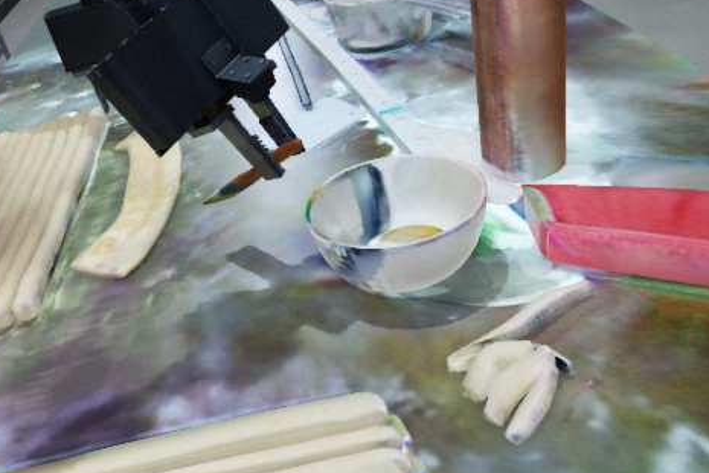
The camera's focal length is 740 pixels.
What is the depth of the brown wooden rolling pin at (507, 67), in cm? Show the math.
Actual span ≈ 7.9 cm
Edge pixels: (474, 67), (565, 67)
Span in the image = 565 − 474 = 91 px
Depth = focal length × actual span ÷ span in the image = 740 × 7.9 ÷ 91 = 64.2 cm
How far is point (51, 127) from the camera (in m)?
1.137
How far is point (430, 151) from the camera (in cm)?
78.7
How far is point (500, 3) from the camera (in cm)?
63.4
